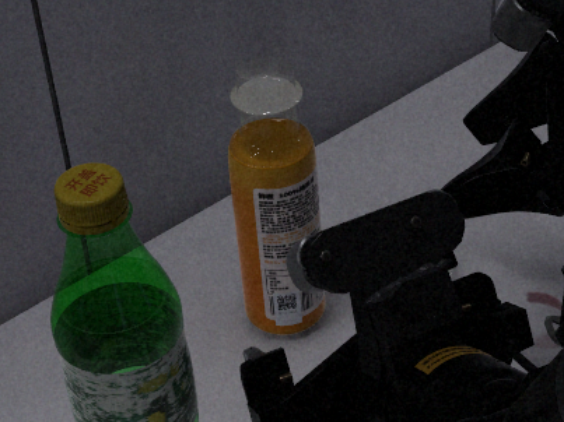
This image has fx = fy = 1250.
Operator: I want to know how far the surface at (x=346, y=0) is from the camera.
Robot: 902 millimeters
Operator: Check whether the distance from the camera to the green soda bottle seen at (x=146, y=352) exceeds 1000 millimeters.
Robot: No
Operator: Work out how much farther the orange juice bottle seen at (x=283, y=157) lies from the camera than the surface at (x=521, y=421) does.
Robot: 281 millimeters
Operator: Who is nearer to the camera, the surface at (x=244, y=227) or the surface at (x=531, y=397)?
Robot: The surface at (x=531, y=397)
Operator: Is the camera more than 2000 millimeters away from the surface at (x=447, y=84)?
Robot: No
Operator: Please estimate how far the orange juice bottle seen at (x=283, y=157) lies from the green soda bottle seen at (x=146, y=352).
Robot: 186 millimeters
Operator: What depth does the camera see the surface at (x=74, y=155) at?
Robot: 803 millimeters
